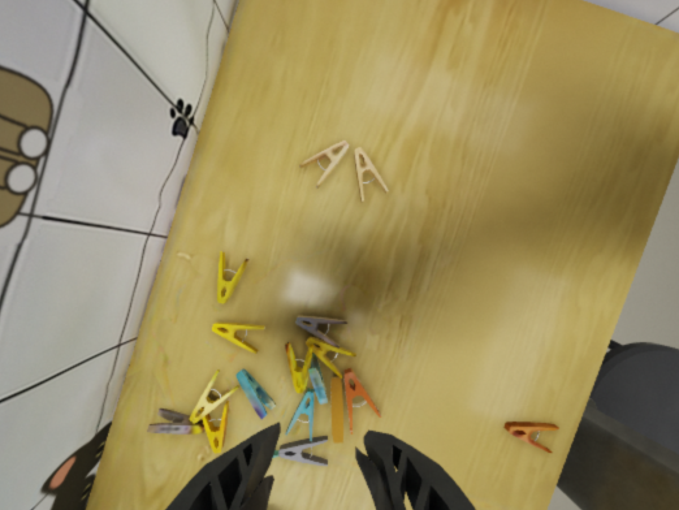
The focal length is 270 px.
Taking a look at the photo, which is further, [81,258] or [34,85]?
[81,258]

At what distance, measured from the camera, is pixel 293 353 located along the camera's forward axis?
0.293m

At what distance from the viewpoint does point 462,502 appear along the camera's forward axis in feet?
0.259

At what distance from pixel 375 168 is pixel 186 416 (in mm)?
340

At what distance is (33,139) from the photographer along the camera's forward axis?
14.2 centimetres

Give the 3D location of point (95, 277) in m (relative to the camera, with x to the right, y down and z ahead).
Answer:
(-0.198, 0.020, 0.210)

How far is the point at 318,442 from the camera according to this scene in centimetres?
28.4

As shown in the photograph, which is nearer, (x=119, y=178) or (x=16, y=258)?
(x=16, y=258)

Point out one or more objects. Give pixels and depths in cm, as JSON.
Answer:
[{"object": "yellow clothespin", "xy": [210, 428], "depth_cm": 27.8}, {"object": "orange clothespin", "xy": [351, 392], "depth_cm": 28.6}, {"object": "light tan clothespin", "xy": [371, 169], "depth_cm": 29.9}]

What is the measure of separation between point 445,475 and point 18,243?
23.9 centimetres

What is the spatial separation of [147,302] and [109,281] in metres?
0.073

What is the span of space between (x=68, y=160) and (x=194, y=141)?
0.149m

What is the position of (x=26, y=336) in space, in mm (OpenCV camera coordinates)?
(-203, 54, 163)

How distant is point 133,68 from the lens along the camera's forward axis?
194 millimetres

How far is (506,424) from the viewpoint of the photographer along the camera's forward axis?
0.995 ft

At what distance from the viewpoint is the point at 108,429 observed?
0.284 m

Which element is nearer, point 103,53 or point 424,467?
point 424,467

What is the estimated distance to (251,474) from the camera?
0.087 metres
